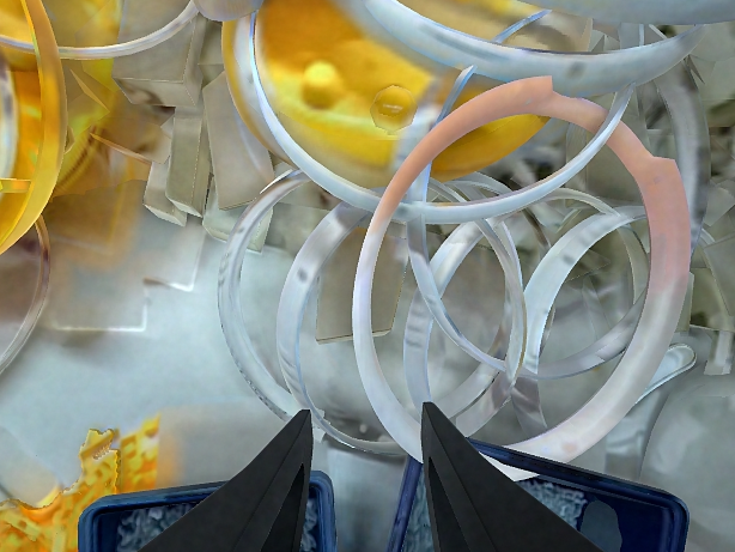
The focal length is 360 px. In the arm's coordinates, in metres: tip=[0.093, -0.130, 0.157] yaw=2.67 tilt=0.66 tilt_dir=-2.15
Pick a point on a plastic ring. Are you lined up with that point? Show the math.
Plastic ring: pixel (667, 277)
Where the gripper would land, going straight down: (351, 395)
Gap right in the picture ≈ 0.168 m
Gap up in the picture ≈ 0.065 m
Picture right, in the arm's axes = (cos(yaw), sin(yaw)) = (cos(2.67), sin(2.67)) = (-0.891, 0.454)
Picture up, in the arm's axes = (-sin(yaw), cos(yaw)) = (-0.454, -0.891)
Move = gap right · picture right + gap up · picture up = 0.168 · (-0.891, 0.454) + 0.065 · (-0.454, -0.891) = (-0.179, 0.018) m
Goal = tip + move = (0.093, -0.130) + (-0.179, 0.018) = (-0.086, -0.112) m
Length of the move = √((-0.179)² + 0.018²) = 0.180 m
Lined up (within 0.02 m)? 0.180 ≥ 0.02, so no
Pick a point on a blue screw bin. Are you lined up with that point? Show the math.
Blue screw bin: pixel (664, 535)
Where the gripper would land, going straight down: (351, 395)
Gap right in the picture ≈ 0.159 m
Gap up in the picture ≈ -0.066 m
Picture right, in the arm's axes = (cos(yaw), sin(yaw)) = (cos(2.67), sin(2.67)) = (-0.891, 0.454)
Picture up, in the arm's axes = (-sin(yaw), cos(yaw)) = (-0.454, -0.891)
Move = gap right · picture right + gap up · picture up = 0.159 · (-0.891, 0.454) + (-0.066) · (-0.454, -0.891) = (-0.112, 0.131) m
Goal = tip + move = (0.093, -0.130) + (-0.112, 0.131) = (-0.019, 0.001) m
Length of the move = √((-0.112)² + 0.131²) = 0.172 m
Lined up (within 0.02 m)? 0.172 ≥ 0.02, so no
